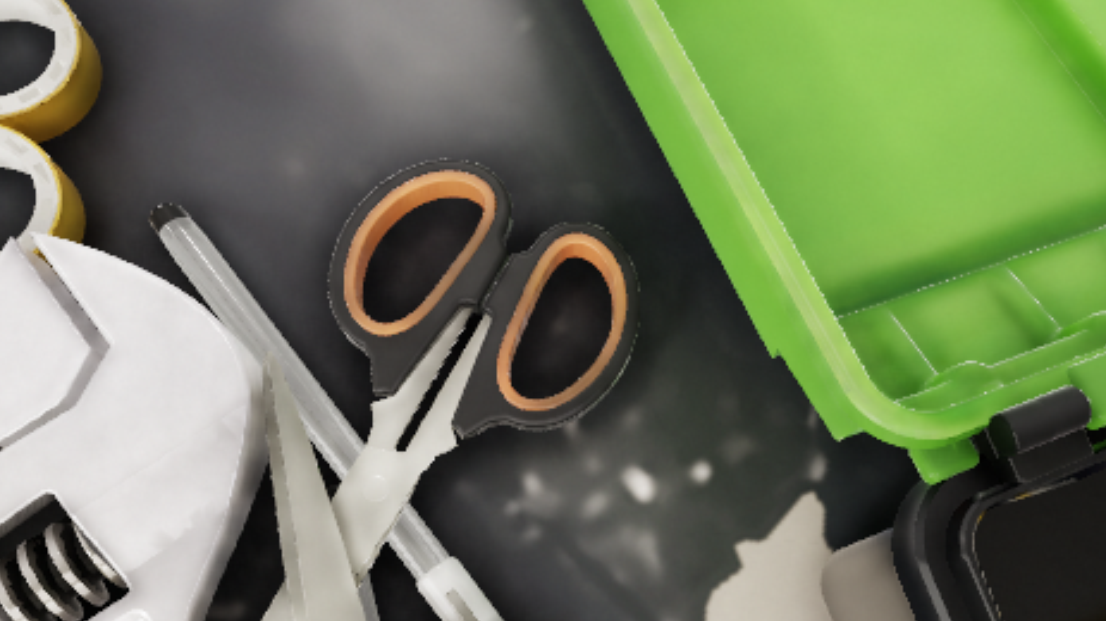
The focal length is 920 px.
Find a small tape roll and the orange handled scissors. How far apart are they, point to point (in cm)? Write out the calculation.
Small tape roll: at (60, 91), depth ~ 19.3 cm
Orange handled scissors: at (464, 397), depth ~ 19.3 cm
Gap across the image ~ 10.7 cm
Depth gap = 19.3 - 19.3 = 0.0 cm
Total distance = sqrt(gap across the image**2 + depth gap**2) = sqrt(10.7**2 + 0.0**2) = 10.7 cm
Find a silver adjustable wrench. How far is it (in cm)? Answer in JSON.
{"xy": [166, 452], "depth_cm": 16.9}
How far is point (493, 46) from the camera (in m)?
0.227
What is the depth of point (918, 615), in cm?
15.0
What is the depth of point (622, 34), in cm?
20.0
